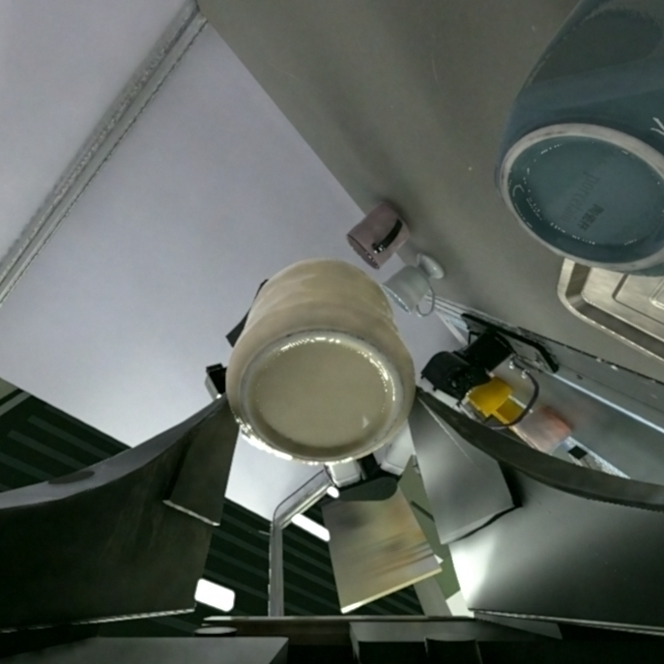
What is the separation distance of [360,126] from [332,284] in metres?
0.359

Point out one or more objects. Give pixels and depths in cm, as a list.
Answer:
- cream mug (335, 403): 12.2 cm
- purple mug (370, 237): 50.0 cm
- yellow mug (482, 398): 85.6 cm
- light grey mug (405, 296): 54.8 cm

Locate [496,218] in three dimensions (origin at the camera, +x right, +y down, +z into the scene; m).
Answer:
(0.173, -0.118, 0.320)

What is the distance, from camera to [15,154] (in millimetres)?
452

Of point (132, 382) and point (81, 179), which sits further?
point (132, 382)

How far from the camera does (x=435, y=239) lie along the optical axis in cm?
48.0

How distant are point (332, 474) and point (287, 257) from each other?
1.693 ft

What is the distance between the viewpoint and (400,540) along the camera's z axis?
0.834m

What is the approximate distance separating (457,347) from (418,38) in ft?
2.715

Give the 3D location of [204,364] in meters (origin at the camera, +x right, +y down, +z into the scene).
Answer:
(-0.361, 0.095, 0.783)

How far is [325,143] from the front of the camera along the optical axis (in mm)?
533

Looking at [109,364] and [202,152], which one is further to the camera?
[109,364]

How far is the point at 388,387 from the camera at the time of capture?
118mm

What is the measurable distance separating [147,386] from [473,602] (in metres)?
0.886

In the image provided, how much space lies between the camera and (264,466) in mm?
937

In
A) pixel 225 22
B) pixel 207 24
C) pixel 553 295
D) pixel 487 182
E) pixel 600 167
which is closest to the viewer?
pixel 600 167

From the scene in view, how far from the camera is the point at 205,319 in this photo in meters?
0.744

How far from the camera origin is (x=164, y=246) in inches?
26.46
